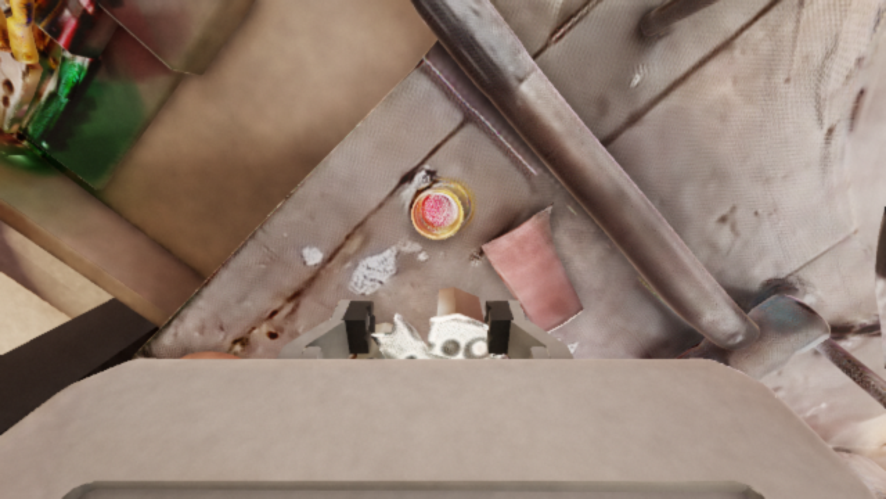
straight-line distance the small yellow bottle cap at 442,216 to the long grey cylinder at 580,161 = 8.9 cm
true width of the small yellow bottle cap = 3.2 cm
